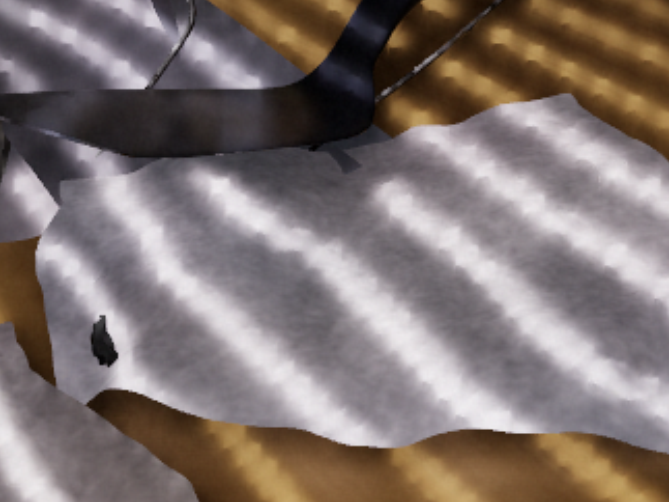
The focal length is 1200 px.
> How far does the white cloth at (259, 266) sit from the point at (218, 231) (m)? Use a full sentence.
The distance separating the point at (218, 231) and the white cloth at (259, 266) is roughly 0.019 meters.
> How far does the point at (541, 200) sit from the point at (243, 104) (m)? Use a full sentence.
The distance separating the point at (243, 104) and the point at (541, 200) is roughly 0.102 meters.
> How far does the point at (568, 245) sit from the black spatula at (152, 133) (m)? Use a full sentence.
The distance separating the black spatula at (152, 133) and the point at (568, 245) is roughly 0.110 meters.
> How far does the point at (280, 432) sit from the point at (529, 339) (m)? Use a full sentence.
The distance separating the point at (529, 339) and the point at (280, 432) is roughly 0.060 meters.
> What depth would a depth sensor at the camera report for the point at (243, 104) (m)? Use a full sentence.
The range from the camera to the point at (243, 104) is 0.369 meters.
